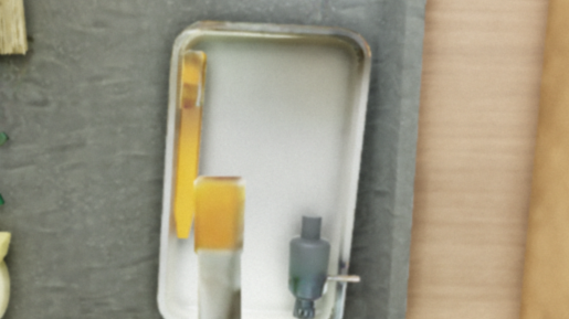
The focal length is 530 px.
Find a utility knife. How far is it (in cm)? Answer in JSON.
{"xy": [190, 115], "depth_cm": 25.7}
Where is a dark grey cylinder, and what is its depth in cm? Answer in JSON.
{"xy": [308, 265], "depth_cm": 25.5}
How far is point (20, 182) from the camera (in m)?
0.270
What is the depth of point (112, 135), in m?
0.268
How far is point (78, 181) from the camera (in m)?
0.271
